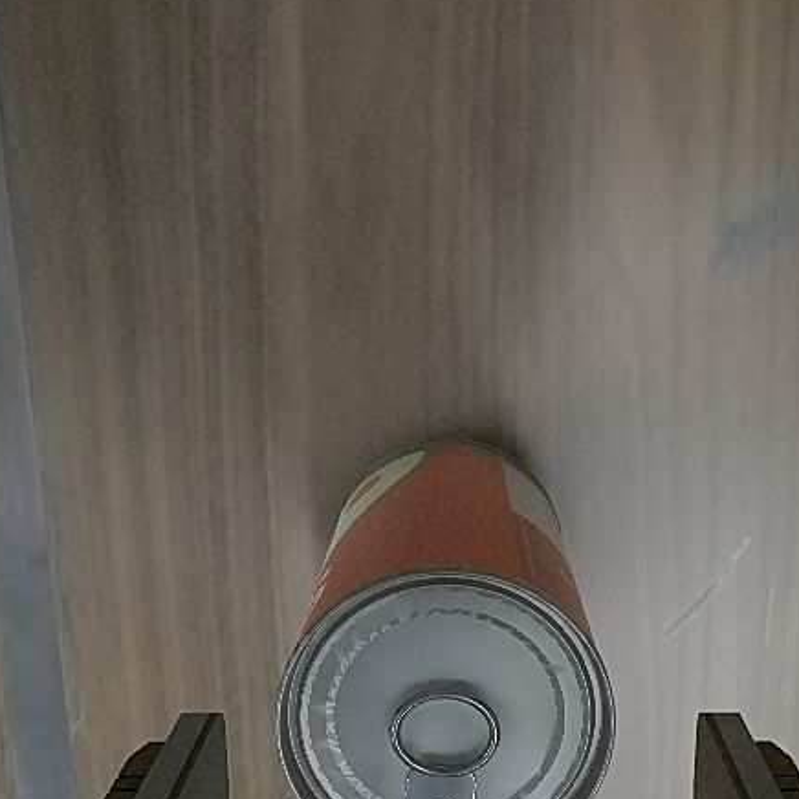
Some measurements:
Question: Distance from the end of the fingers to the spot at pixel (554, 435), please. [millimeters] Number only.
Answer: 115

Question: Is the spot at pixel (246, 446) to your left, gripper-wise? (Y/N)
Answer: Y

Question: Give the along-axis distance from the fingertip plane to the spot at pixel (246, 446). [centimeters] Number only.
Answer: 10.6

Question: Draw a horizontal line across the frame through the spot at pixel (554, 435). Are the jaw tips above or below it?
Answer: below

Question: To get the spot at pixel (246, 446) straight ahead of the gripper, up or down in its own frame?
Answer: up

